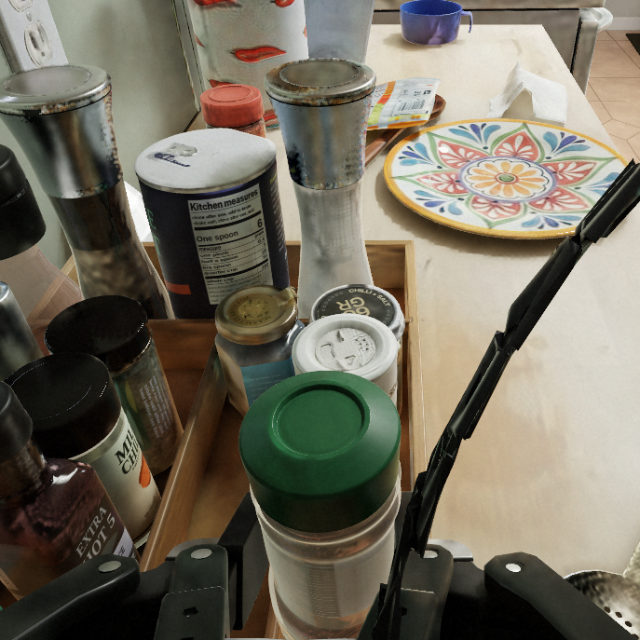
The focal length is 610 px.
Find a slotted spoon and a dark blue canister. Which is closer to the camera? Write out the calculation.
Slotted spoon: at (633, 610), depth ≈ 30.8 cm
Dark blue canister: at (183, 195), depth ≈ 35.2 cm
Compare the depths: 30.8 < 35.2
Answer: slotted spoon
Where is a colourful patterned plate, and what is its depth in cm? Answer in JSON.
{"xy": [539, 198], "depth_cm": 62.3}
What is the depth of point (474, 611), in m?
0.132
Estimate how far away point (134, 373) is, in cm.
31.6
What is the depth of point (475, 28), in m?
1.121
